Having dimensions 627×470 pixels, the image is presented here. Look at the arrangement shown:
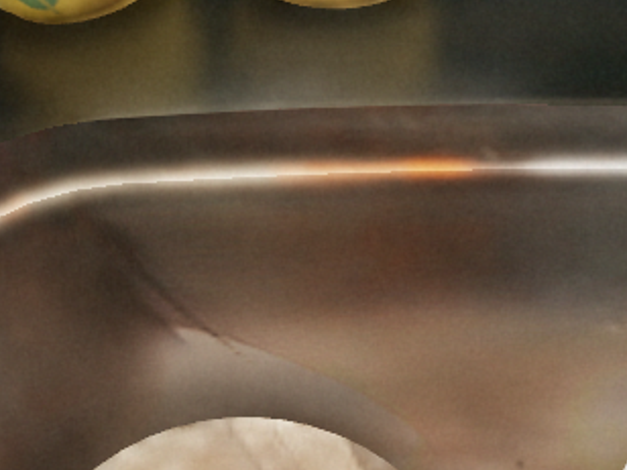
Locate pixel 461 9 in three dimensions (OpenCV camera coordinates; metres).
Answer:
(0.037, -0.058, 0.184)

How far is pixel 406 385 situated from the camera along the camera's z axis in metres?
0.24

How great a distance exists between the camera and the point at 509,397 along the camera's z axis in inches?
9.96

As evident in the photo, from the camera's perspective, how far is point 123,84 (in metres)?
0.16

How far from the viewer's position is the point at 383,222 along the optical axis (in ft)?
0.62

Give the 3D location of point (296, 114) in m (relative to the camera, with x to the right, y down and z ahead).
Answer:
(-0.004, -0.026, 0.159)

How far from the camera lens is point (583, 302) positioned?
218mm

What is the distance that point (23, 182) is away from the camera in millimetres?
163

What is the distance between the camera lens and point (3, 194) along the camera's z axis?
6.36 inches

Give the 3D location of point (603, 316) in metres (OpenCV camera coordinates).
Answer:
(0.091, 0.025, 0.224)

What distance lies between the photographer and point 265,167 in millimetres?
170

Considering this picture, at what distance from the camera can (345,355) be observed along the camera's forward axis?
230mm
